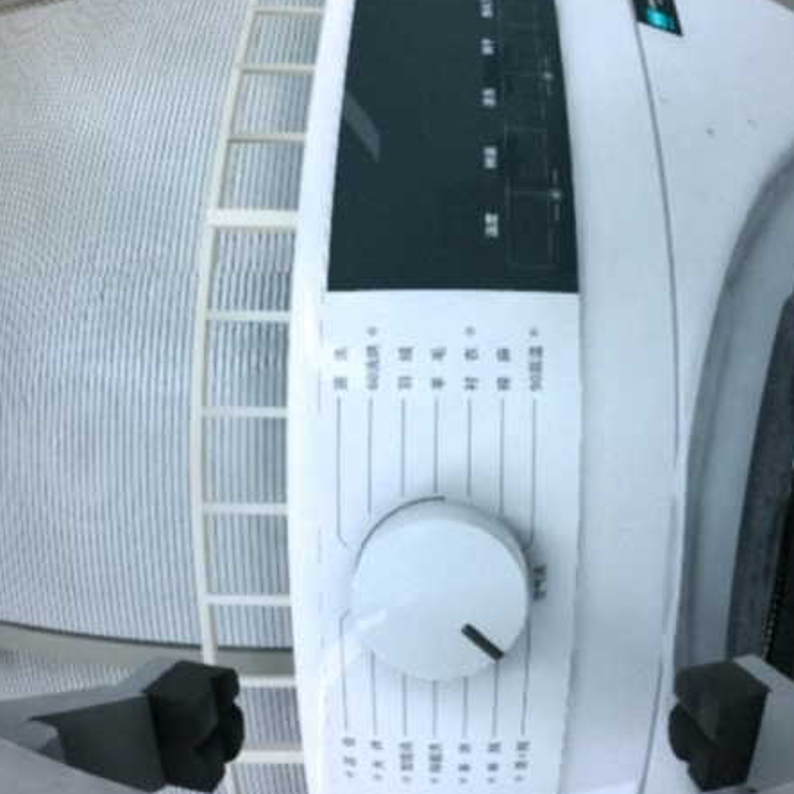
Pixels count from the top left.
move to the spot at (372, 394) in tool frame - 2.6 centimetres left, then 6.1 centimetres up, then 8.7 centimetres forward
the spot at (499, 342) horizontal side vs hand - right
end effector approach distance the spot at (499, 342) - 8.7 centimetres
the spot at (567, 705) forward distance from tips along the gripper's pointing direction - 9.0 centimetres
side shift to align with the spot at (567, 705) - 4.1 centimetres right
